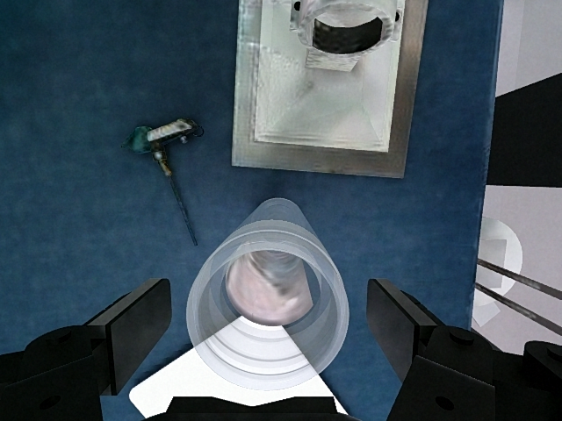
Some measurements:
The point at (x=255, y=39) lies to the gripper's left.
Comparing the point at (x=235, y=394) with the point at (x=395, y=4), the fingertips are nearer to the point at (x=395, y=4).
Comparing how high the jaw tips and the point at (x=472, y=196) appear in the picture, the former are lower.
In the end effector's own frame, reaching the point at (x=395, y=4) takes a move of 81 mm right, 167 mm up and 71 mm forward.
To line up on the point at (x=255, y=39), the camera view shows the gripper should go up.
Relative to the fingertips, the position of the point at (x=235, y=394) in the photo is lower.
